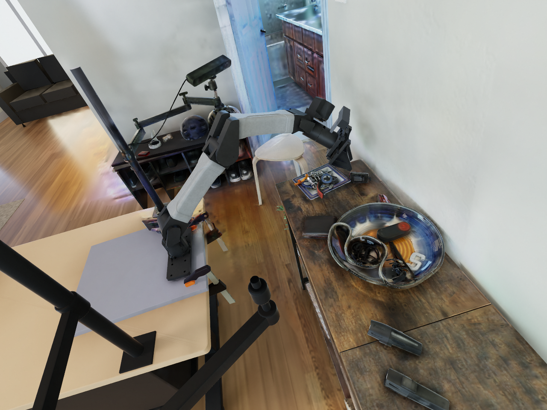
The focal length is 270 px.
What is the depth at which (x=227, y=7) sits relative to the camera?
1.911m

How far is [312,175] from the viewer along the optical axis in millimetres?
952

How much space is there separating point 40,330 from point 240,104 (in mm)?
1892

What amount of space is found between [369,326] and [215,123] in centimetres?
62.8

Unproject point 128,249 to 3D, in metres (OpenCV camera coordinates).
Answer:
(-0.493, 0.151, 0.920)

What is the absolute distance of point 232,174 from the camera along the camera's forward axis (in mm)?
2342

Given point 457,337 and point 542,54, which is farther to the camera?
point 457,337

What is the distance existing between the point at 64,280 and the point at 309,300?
3.568 feet

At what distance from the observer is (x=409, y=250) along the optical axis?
70.8 cm

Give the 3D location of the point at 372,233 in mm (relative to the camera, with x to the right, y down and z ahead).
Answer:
(281, 82, 770)

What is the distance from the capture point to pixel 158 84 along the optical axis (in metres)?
2.039

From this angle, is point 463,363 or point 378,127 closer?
point 463,363

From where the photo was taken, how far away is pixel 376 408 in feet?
1.635

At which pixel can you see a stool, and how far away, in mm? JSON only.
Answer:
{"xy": [283, 146], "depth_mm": 1807}

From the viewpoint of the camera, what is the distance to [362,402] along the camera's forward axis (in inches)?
20.01

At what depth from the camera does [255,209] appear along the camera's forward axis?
208.2 cm

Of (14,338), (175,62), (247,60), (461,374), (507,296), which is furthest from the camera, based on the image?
(247,60)

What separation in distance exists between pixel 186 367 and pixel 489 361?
3.267ft
